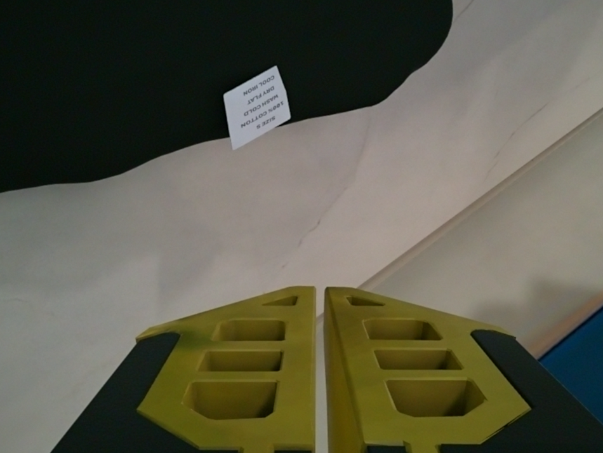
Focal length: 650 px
Of the surface at [560, 373] and the surface at [249, 366], which lies nearer to the camera?
[a] the surface at [560, 373]
[b] the surface at [249, 366]
b
Which is closer: the surface at [115, 274], the surface at [238, 94]?
[a] the surface at [115, 274]
[b] the surface at [238, 94]
b
From the camera, how far is the surface at [123, 110]?
[a] 41 centimetres
[b] 24 centimetres
[c] 14 centimetres
b
Along the viewing direction, how far away is the surface at [32, 448]?
[a] 369 centimetres
[b] 177 centimetres
[c] 41 centimetres
[d] 85 centimetres
c
What is the distance between the surface at [249, 366] and the surface at [123, 110], measured point to point?
[a] 17 centimetres
[b] 35 centimetres
a
